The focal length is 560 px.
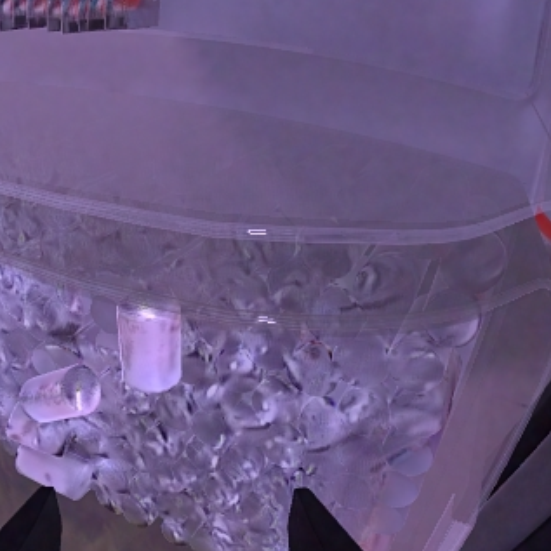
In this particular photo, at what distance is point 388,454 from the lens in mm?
201

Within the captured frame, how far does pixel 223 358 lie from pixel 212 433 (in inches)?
1.61

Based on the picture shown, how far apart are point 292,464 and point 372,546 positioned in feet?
0.191

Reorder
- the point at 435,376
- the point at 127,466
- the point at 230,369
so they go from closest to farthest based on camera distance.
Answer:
the point at 435,376 < the point at 230,369 < the point at 127,466

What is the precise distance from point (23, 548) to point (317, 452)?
0.477ft

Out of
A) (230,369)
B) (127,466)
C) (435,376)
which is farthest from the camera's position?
(127,466)

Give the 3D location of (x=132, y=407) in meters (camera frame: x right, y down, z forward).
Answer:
(-0.065, 0.061, 0.247)

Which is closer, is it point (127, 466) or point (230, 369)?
point (230, 369)

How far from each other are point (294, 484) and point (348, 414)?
4.6 cm

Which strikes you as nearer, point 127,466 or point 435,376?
point 435,376

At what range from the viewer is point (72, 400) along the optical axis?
9.12 inches

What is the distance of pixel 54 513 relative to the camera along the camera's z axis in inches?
4.20

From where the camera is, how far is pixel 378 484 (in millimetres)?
207

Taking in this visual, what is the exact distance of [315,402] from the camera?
0.208 m

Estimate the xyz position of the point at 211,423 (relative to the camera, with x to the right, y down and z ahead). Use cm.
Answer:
(-2.6, 6.2, 23.0)

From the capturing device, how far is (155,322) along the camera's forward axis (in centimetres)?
19.4

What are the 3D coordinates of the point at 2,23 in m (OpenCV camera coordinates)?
(-0.107, -0.105, 0.194)

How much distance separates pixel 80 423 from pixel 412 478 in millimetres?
170

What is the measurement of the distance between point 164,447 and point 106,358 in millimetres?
51

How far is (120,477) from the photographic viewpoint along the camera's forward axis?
0.276m

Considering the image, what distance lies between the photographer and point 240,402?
225 millimetres

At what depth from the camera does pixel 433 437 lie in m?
0.196
